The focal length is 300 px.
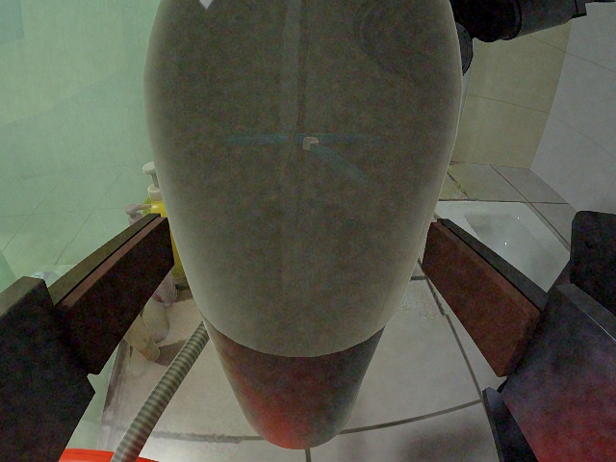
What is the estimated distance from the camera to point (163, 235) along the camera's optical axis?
0.076m

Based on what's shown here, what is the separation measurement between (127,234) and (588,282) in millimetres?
315

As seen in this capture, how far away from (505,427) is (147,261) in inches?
15.58

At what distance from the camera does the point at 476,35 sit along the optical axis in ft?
0.875

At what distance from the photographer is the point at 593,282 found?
18.3 centimetres

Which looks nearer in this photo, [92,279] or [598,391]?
[598,391]

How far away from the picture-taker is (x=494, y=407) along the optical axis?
27.4 centimetres

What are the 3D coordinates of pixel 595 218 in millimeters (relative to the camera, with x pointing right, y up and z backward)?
(372, 17, -269)

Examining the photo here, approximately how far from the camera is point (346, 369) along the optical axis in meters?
0.073

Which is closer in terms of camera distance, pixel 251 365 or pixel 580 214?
pixel 251 365

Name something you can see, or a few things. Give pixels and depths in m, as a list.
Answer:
- grey-brown bottle [244, 147]: 0.032 m
- grey shower hose [164, 396]: 0.144 m

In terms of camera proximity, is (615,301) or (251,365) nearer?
(251,365)

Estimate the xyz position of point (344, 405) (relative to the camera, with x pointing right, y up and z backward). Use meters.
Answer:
(0.013, -0.065, -0.100)

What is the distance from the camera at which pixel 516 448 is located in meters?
0.227

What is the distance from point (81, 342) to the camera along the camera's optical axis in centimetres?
3.9

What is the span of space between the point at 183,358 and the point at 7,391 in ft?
0.544

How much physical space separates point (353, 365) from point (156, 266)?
5.7 cm

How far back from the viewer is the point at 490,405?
0.276m
